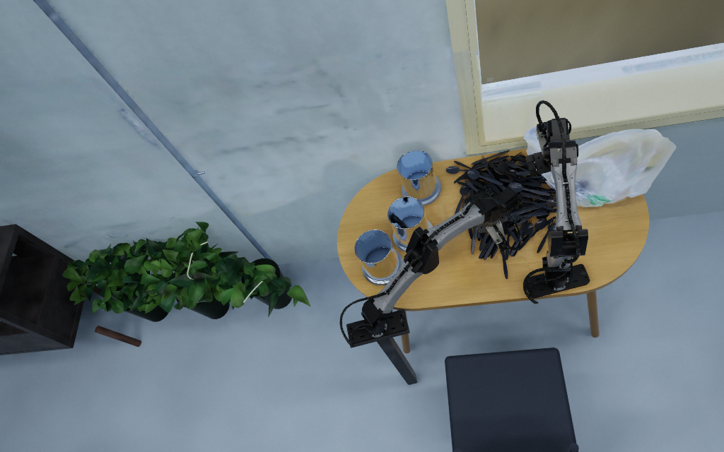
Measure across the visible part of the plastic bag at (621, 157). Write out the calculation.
Physical size ≈ 22.9 cm
Edge pixels: (616, 132), (631, 197)
Size in pixels = √((631 - 616)² + (197 - 132)²) = 67 px
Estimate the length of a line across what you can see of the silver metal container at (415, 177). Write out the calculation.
Physical size ≈ 12.2 cm
Edge pixels: (401, 181), (434, 174)
Size in pixels = √((434 - 401)² + (181 - 174)²) = 34 px
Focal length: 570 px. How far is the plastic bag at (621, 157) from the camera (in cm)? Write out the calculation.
Distance from the camera = focal length · physical size / size in pixels = 570 · 22.9 / 67 = 194.8 cm
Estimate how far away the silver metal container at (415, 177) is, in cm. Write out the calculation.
Distance from the camera = focal length · physical size / size in pixels = 570 · 12.2 / 34 = 204.5 cm
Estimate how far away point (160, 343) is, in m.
3.01
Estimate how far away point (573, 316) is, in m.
2.57
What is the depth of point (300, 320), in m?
2.88
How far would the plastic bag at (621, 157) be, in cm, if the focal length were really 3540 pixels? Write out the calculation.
Distance from the camera = focal length · physical size / size in pixels = 3540 · 22.9 / 67 = 1209.9 cm
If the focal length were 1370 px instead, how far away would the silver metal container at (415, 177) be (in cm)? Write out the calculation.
Distance from the camera = focal length · physical size / size in pixels = 1370 · 12.2 / 34 = 491.6 cm
